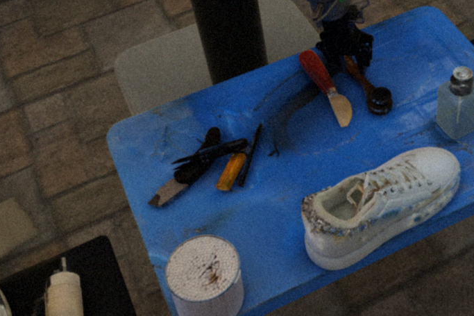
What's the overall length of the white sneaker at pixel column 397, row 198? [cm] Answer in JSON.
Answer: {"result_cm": 25.3}
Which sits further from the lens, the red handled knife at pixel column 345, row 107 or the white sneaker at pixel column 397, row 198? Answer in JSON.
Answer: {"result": "red handled knife"}
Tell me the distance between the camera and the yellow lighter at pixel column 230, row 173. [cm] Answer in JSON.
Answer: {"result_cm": 108.3}
